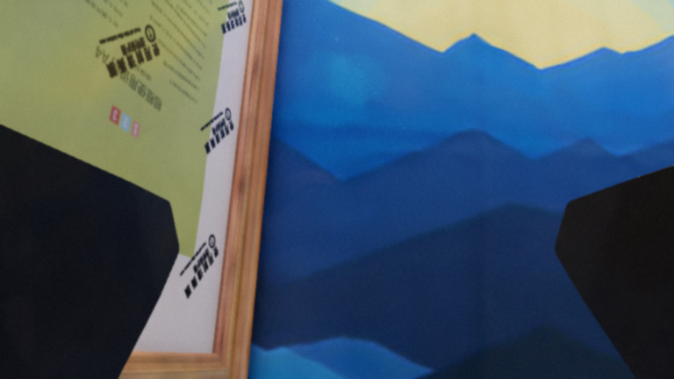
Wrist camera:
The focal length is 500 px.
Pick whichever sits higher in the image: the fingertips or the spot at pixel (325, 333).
The fingertips are higher in the image.
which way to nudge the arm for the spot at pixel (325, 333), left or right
I'd say left.
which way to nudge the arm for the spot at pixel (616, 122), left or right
I'd say right.
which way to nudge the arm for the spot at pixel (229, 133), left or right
I'd say left.
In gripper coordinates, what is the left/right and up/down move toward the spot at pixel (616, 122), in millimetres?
Shift 202 mm right and 96 mm down.
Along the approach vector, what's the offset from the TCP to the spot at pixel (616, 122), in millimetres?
Approx. 265 mm.
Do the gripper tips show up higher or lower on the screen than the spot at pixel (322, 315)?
The gripper tips are higher in the 2D image.
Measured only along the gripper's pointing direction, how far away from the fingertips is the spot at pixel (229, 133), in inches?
Close to 8.2 in.
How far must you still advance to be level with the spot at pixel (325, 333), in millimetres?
Around 146 mm forward.
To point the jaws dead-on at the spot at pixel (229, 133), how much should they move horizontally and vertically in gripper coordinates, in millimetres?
It's 73 mm left and 78 mm down in the gripper's frame.
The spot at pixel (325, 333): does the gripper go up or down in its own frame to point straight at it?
The gripper should go down.
